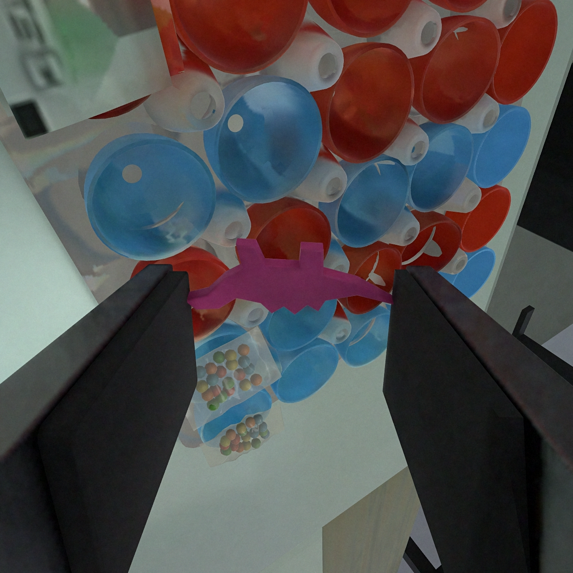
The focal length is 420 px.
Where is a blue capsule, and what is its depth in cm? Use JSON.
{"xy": [164, 180], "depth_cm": 11.2}
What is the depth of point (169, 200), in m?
0.113
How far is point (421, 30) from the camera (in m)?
0.106
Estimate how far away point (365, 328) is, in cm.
19.7
